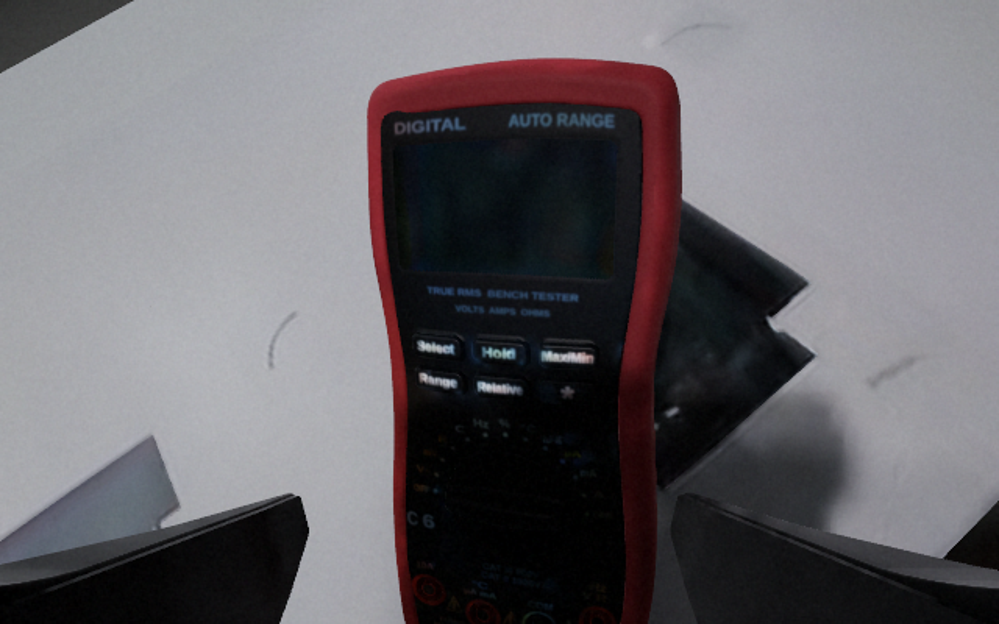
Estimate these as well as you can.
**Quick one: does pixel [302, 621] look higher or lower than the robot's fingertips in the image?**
Lower.

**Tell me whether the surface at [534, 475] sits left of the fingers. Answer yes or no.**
No.

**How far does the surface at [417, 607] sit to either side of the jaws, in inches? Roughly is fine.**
Left by 1 in.

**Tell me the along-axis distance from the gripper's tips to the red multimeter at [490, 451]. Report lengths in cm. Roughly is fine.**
4 cm.

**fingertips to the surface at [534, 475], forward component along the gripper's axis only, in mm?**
33 mm.

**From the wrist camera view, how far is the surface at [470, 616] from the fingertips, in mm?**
83 mm.

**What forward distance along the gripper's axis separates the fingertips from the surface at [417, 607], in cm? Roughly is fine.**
3 cm.

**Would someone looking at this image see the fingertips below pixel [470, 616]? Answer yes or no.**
No.

